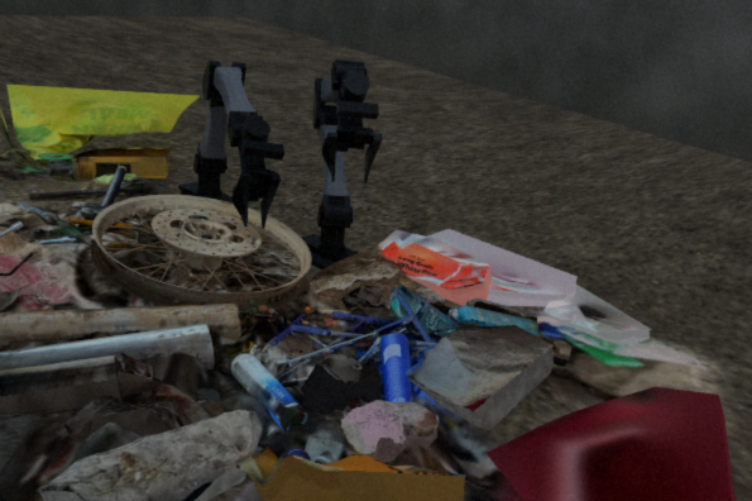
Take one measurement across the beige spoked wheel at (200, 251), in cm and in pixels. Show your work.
True span ≈ 48.5 cm
Endpoints: (92, 243), (312, 261)
Apparent span = √((312 - 92)² + (261 - 243)²) = 221 px
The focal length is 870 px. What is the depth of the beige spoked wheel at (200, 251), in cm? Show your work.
Depth = focal length × true span / apparent span = 870 × 48.5 / 221 = 190.9 cm
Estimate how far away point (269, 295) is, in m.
1.962
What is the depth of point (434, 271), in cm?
207.5
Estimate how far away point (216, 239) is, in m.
2.031
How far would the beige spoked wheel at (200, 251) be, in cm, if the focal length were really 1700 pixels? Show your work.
Depth = focal length × true span / apparent span = 1700 × 48.5 / 221 = 373.1 cm
